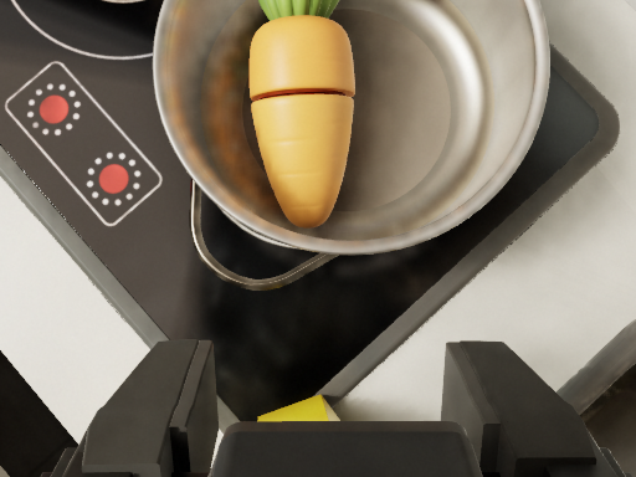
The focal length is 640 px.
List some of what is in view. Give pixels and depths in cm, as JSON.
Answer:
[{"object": "carrot", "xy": [309, 190], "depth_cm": 21.7}]

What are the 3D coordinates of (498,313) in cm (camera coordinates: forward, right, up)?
(24.2, 6.9, -2.9)

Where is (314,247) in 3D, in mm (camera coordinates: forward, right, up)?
(190, -1, -3)

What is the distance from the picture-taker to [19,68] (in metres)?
0.253

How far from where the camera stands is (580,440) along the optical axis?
0.101 metres

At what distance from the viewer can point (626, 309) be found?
24.1 cm

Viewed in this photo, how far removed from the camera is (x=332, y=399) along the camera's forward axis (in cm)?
23.7

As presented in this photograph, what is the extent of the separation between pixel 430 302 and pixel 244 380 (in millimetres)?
76

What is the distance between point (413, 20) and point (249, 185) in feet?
0.300

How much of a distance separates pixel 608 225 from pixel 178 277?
0.544ft

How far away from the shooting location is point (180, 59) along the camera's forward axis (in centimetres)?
21.3

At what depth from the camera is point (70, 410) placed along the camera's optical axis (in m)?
0.242

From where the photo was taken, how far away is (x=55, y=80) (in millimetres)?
252

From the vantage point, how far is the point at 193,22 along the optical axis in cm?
21.7

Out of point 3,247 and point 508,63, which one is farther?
point 3,247

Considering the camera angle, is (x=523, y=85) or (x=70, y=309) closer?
(x=523, y=85)

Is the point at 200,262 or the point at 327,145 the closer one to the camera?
the point at 327,145

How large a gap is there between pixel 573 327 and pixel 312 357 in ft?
0.325
